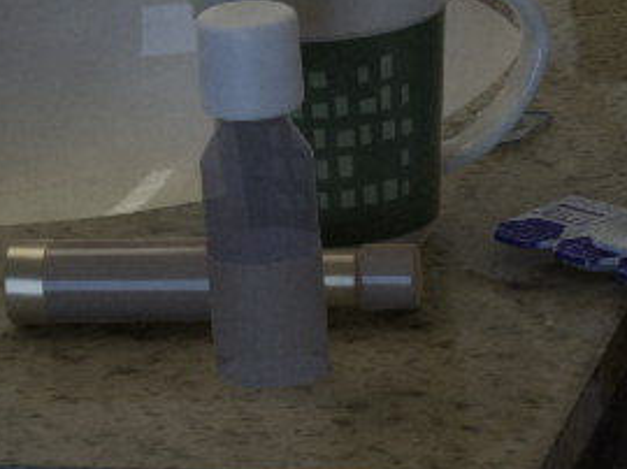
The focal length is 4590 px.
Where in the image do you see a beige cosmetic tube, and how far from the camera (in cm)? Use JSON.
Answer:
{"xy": [94, 282], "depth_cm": 150.8}

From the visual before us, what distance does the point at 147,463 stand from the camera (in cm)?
139.9

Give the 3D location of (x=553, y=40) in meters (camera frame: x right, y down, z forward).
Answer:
(0.095, -0.076, 1.810)

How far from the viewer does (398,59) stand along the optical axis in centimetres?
153.5

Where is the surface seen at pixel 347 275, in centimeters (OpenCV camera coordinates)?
(1.1, 1.3, 149.9)

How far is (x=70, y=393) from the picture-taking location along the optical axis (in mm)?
1462

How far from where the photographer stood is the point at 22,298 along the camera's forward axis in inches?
59.57

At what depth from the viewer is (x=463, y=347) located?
147.8 cm

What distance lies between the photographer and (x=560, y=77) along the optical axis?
69.30 inches

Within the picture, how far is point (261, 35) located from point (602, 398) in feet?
0.535

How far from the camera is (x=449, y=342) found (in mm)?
1483

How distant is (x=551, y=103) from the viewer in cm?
172.9

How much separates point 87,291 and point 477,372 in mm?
140
